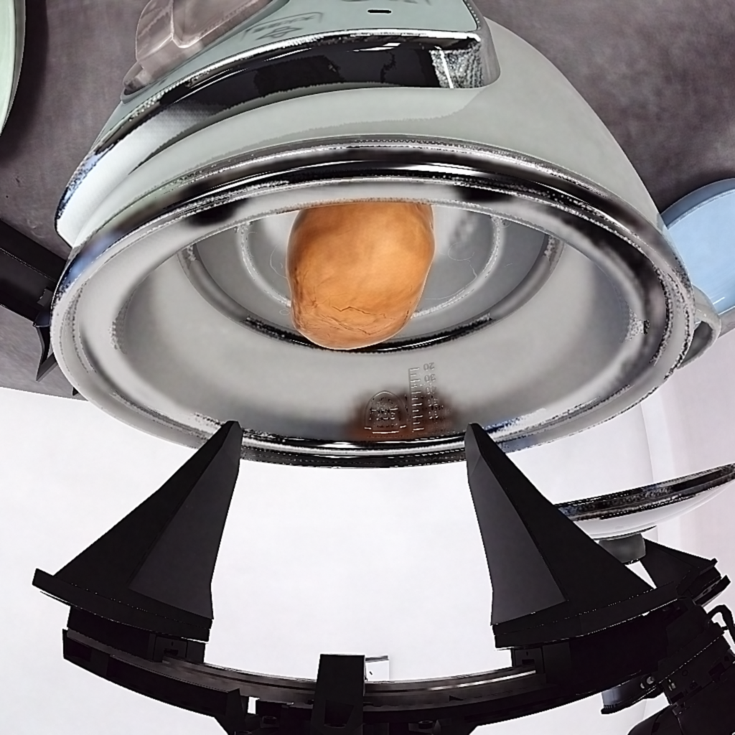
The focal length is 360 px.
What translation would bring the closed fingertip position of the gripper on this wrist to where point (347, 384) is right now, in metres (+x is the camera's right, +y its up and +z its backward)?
(-0.008, 0.009, -0.133)

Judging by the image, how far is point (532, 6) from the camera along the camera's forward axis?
8.4 cm

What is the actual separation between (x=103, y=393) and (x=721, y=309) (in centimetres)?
48.9

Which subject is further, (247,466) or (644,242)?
(247,466)

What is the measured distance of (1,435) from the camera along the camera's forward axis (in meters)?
0.46

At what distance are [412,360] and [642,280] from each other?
197 mm

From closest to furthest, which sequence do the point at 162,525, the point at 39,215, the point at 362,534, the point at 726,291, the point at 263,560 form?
the point at 162,525 → the point at 39,215 → the point at 726,291 → the point at 263,560 → the point at 362,534

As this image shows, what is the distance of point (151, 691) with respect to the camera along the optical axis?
57mm

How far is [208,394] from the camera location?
0.19 metres

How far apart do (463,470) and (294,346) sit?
56.5cm

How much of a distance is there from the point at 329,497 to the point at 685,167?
658 mm

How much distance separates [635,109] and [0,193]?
0.40 metres

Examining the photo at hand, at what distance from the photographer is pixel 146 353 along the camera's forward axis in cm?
13.4

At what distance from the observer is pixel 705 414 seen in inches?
27.61

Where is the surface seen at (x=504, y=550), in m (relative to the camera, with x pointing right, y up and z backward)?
(0.039, -0.052, -0.089)

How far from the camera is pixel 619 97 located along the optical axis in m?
0.12

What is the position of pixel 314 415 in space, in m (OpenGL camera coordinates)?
(-0.036, -0.032, -0.240)

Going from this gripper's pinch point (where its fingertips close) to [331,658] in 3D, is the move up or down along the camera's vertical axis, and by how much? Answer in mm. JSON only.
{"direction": "down", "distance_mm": 45}

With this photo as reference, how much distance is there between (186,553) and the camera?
8.3 cm

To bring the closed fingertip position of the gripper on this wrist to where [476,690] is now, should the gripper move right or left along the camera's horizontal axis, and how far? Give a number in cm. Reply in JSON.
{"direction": "right", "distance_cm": 3.3}

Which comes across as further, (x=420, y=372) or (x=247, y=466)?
(x=247, y=466)

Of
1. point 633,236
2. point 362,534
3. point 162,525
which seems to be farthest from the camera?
point 362,534

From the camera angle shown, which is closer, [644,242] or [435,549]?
[644,242]

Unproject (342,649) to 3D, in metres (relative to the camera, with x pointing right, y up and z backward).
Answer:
(-0.044, -0.506, -0.510)

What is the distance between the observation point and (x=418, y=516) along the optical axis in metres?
0.65

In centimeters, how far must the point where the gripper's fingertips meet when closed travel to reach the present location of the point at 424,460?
13.7

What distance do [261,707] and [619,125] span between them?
0.29m
